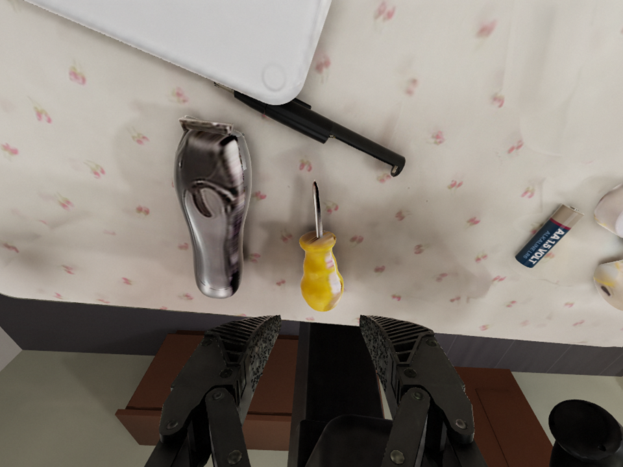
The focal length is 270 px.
I'd like the distance from the camera to the yellow screwdriver at (x=317, y=261). (Unit: metres) Just the number. -> 0.191
Report the point-to-point distance between the spot at pixel (x=427, y=428) and the spot at pixel (x=203, y=82). (Unit: metres) Just the number. -> 0.196
So how far away from us is the grey hair clipper at (x=206, y=172) in this picture? (Unit: metres) Just the number. -> 0.149
How far away from the viewer does the spot at pixel (x=207, y=157) sit? (Unit: metres) Just the number. -> 0.147
What's the depth of the spot at pixel (x=427, y=428) in this frame? (Unit: metres) Just the number. -> 0.101
